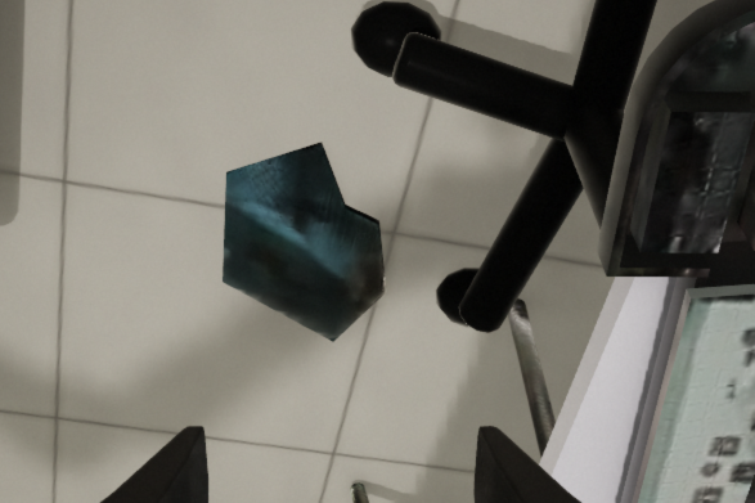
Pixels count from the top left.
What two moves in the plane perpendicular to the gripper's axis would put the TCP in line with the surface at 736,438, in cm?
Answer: right by 13.7 centimetres / down by 10.9 centimetres
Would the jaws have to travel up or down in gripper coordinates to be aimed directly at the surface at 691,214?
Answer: down
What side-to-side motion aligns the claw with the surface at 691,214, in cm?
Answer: right by 10.9 centimetres
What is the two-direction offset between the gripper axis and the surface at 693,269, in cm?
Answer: right by 11.2 centimetres / down by 4.4 centimetres
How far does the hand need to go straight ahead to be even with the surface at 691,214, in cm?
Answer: 14.7 centimetres
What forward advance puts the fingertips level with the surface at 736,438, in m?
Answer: 0.140 metres
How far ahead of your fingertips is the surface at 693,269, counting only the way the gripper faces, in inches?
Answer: 5.7 inches
